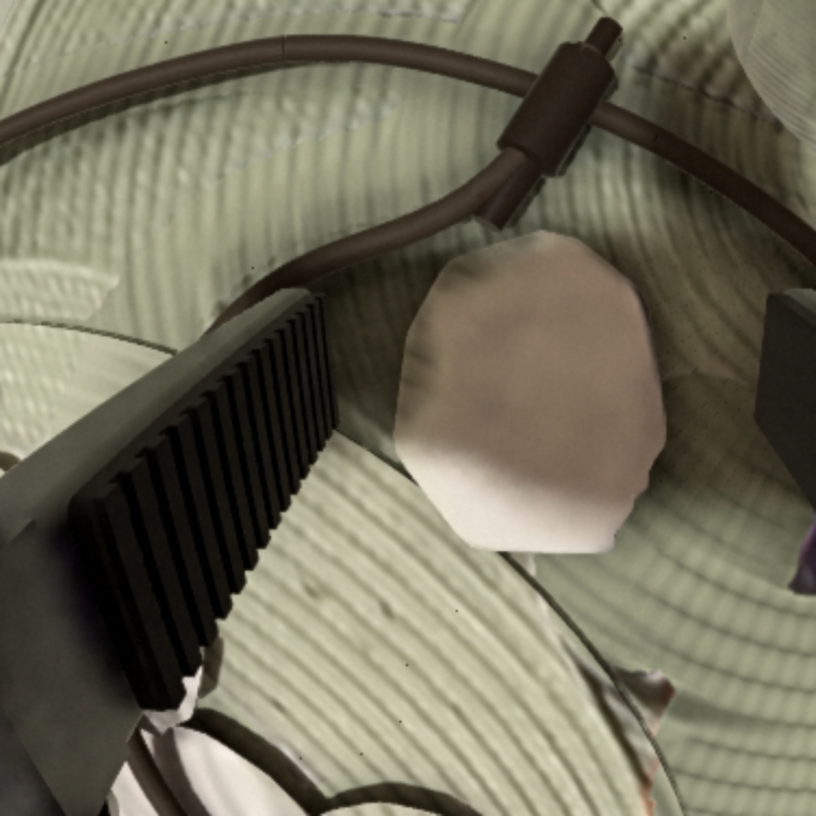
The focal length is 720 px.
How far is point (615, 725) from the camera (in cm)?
13.0
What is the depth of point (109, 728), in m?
0.048
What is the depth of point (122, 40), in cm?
12.3
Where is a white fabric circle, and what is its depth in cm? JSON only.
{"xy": [478, 422], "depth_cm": 12.1}
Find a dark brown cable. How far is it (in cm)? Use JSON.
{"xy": [534, 150], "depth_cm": 11.0}
